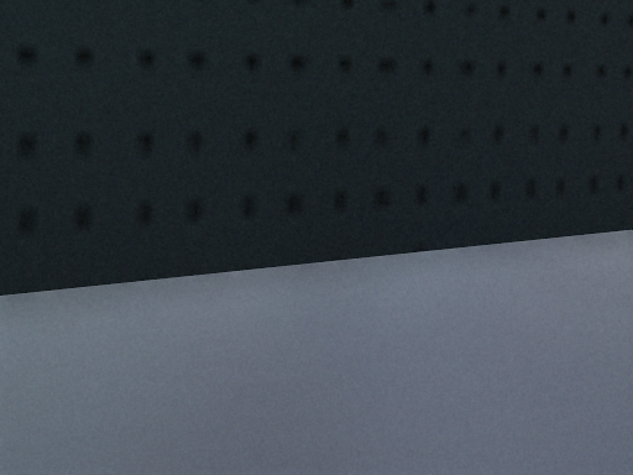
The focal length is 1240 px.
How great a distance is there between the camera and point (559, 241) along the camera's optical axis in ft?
2.04

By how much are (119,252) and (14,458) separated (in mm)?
208

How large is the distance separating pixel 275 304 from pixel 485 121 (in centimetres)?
19.4

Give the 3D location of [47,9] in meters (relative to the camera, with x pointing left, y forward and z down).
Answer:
(0.095, 0.440, -0.081)

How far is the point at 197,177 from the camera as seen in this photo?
490mm

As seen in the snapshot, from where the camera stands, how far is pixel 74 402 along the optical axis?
0.31 meters

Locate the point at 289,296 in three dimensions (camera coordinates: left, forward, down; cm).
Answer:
(1.0, 45.9, 2.2)

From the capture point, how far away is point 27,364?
0.35 m

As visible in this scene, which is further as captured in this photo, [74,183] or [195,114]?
[195,114]

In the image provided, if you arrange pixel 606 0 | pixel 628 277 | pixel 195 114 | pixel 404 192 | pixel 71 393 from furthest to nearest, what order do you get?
pixel 606 0
pixel 404 192
pixel 628 277
pixel 195 114
pixel 71 393

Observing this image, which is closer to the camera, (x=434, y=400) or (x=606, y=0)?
(x=434, y=400)

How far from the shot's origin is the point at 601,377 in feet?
1.16

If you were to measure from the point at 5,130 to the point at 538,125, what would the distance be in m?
0.28

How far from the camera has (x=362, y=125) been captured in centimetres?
54.2

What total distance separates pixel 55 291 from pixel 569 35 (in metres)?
0.30

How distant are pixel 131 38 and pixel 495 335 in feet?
0.58

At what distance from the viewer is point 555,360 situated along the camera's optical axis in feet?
1.22

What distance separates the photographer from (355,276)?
19.89 inches

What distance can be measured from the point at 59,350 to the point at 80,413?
66 millimetres

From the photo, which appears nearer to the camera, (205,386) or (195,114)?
(205,386)

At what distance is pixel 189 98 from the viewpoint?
0.48m

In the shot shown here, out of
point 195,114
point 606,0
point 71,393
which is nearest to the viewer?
point 71,393

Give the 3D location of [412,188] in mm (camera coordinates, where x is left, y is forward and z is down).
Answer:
(-44, 567, -22)
